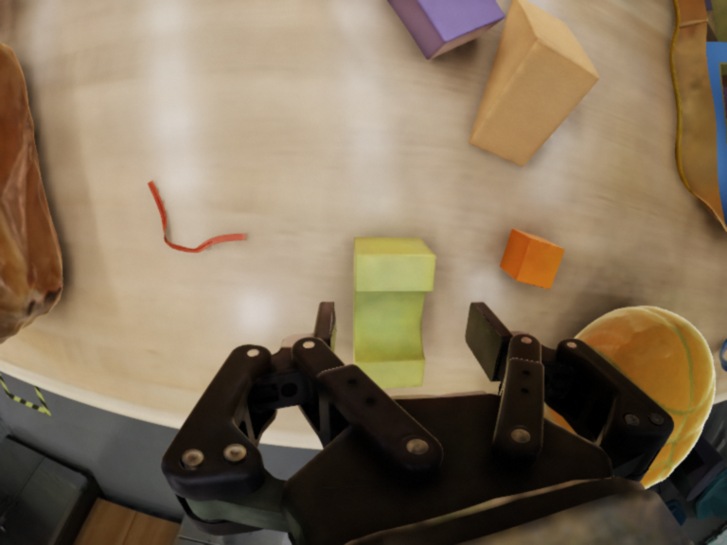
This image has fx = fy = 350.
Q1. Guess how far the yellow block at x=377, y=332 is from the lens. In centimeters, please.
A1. It's 18.9 cm away.

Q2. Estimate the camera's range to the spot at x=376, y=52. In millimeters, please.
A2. Estimated at 161 mm.

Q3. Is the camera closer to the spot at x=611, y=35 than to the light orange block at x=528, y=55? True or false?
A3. false

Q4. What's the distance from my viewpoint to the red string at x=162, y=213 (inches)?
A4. 7.1 in or so.

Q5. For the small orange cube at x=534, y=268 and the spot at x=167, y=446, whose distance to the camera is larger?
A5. The spot at x=167, y=446 lies farther out.

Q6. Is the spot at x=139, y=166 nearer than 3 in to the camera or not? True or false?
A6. false

